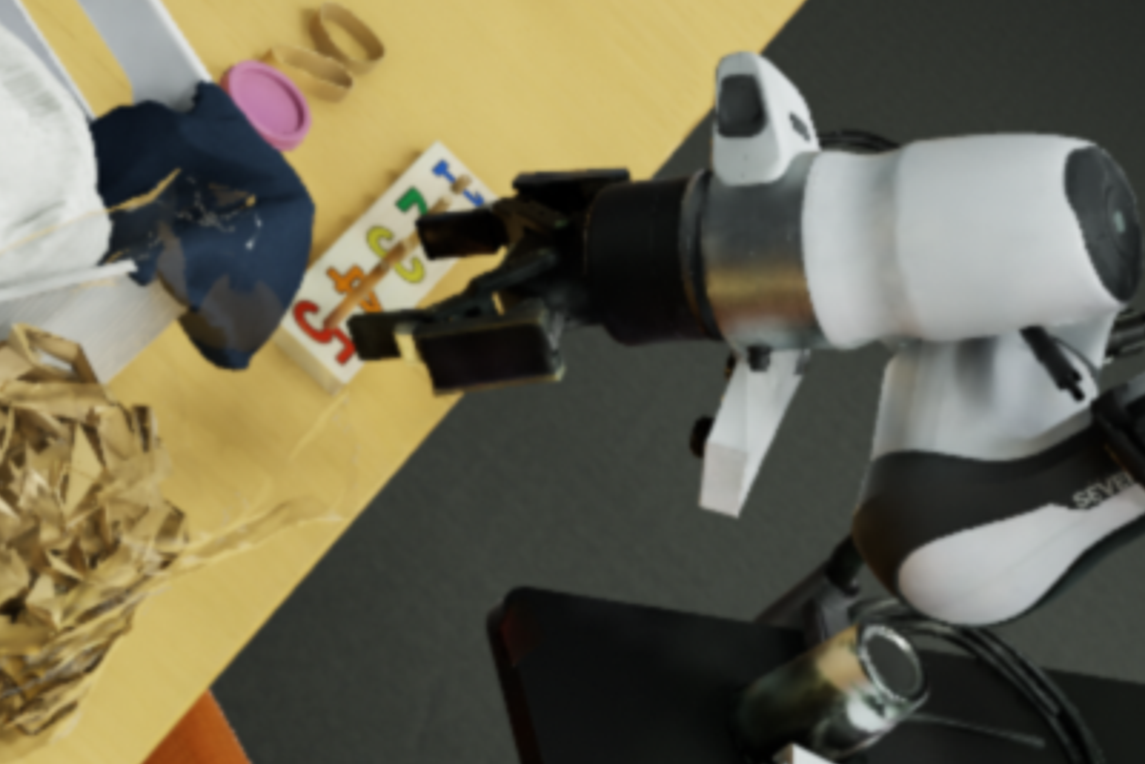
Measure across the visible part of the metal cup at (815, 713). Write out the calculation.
Physical size ≈ 10.9 cm
Edge pixels: (738, 756), (921, 656)
Size in the image = √((921 − 738)² + (756 − 656)²) = 209 px
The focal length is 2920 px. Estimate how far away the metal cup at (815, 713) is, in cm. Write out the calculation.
Distance = focal length × physical size / size in the image = 2920 × 10.9 / 209 = 152.3 cm
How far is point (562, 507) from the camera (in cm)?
276.6
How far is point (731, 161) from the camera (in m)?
1.268
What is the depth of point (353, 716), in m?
2.428
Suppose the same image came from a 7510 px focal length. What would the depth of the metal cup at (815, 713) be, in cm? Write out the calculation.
Distance = focal length × physical size / size in the image = 7510 × 10.9 / 209 = 391.7 cm
